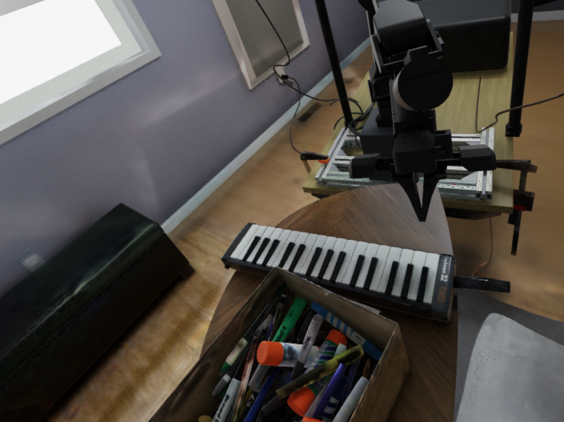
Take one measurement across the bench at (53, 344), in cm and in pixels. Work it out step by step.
True size ≈ 52.8 cm
Edge pixels: (4, 294), (82, 374)
Size in pixels = √((82 − 4)² + (374 − 294)²) = 112 px
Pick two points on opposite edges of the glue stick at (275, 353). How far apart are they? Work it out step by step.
True size ≈ 5.2 cm
Edge pixels: (257, 352), (297, 356)
Size in pixels = √((297 − 257)² + (356 − 352)²) = 40 px
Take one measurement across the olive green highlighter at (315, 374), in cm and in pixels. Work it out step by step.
True size ≈ 7.8 cm
Edge pixels: (277, 395), (337, 362)
Size in pixels = √((337 − 277)² + (395 − 362)²) = 68 px
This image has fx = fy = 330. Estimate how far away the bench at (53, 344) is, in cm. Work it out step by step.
Distance from the camera = focal length × true size / size in pixels = 330 × 52.8 / 112 = 155.6 cm
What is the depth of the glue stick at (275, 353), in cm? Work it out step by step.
Distance from the camera = focal length × true size / size in pixels = 330 × 5.2 / 40 = 42.9 cm
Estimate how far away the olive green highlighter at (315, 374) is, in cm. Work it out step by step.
Distance from the camera = focal length × true size / size in pixels = 330 × 7.8 / 68 = 37.9 cm
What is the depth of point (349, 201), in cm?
70.7
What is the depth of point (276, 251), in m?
0.601
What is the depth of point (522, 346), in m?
0.695
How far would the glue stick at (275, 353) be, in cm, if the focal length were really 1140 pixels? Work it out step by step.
Distance from the camera = focal length × true size / size in pixels = 1140 × 5.2 / 40 = 148.2 cm
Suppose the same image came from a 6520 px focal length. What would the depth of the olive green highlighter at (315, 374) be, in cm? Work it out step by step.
Distance from the camera = focal length × true size / size in pixels = 6520 × 7.8 / 68 = 747.9 cm
